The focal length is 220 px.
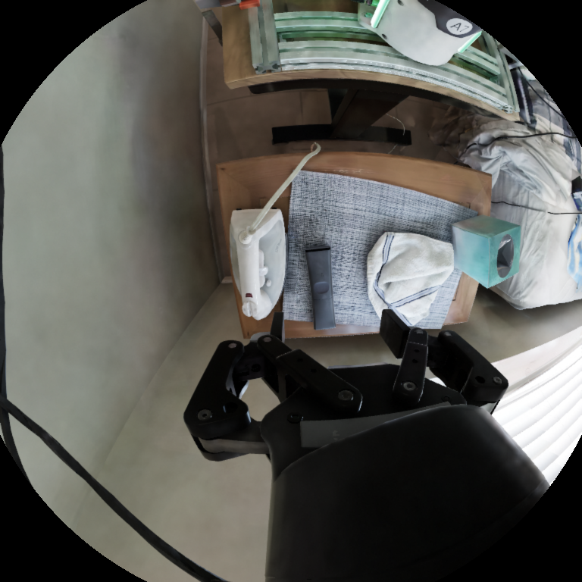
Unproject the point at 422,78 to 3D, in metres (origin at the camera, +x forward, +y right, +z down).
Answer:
(0.198, 0.214, -0.346)

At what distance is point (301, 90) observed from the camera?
732 millimetres

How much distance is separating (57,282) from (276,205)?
454 millimetres

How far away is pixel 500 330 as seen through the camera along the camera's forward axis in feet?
1.84

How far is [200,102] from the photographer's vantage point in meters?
0.71

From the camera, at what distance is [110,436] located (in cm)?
30.6

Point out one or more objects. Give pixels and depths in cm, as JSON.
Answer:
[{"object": "dark gray remote control", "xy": [319, 264], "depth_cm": 43.5}, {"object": "iron power cord", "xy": [251, 228], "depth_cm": 28.0}, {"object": "white towel", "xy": [402, 269], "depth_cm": 43.1}, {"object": "teal tissue box", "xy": [495, 242], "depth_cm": 28.5}, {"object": "white clothes iron", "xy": [270, 273], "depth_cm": 42.8}]

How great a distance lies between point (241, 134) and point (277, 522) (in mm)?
1140

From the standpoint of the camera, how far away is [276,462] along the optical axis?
0.05 metres

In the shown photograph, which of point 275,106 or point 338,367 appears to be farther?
point 275,106

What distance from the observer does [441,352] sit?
109 millimetres

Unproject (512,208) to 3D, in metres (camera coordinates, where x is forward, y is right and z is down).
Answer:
(0.442, 0.735, -0.275)

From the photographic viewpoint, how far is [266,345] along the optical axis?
111 mm

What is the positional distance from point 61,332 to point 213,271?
2.621ft

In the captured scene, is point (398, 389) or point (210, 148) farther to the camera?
point (210, 148)

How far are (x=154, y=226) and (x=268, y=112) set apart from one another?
72.9 cm

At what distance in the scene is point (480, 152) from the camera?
437 millimetres
